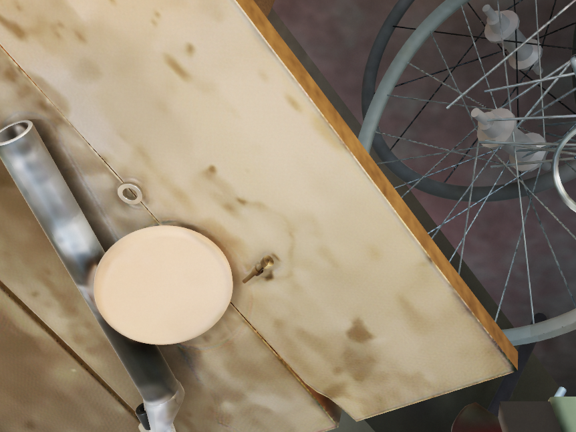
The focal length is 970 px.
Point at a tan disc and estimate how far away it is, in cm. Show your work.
Pixel: (167, 303)
Edges: (93, 284), (232, 284)
Size in the image = 232 - 93 = 139 px
Real size ≈ 8.8 cm
Distance = focal length × real size / size in the image = 970 × 8.8 / 139 = 61.4 cm
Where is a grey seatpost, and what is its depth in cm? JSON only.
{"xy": [23, 141], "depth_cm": 57.6}
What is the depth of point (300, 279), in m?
0.632
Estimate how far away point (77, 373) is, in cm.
73.8
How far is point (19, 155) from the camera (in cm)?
57.8
